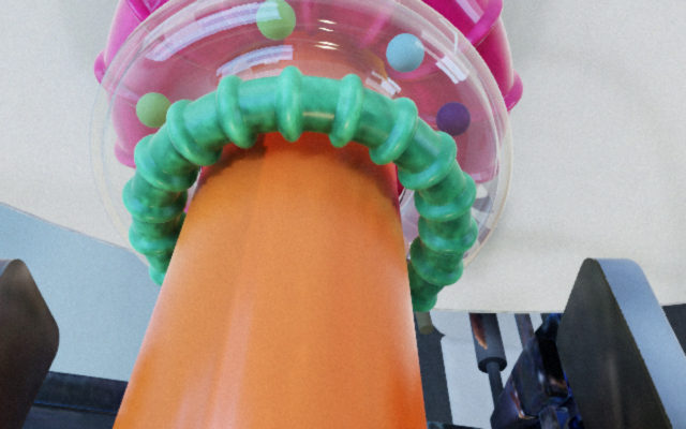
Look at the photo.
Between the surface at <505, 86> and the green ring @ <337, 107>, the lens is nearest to the green ring @ <337, 107>.
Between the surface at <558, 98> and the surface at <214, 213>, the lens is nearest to the surface at <214, 213>.
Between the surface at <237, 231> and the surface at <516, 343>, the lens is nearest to the surface at <237, 231>.
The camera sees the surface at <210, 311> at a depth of 69 mm.
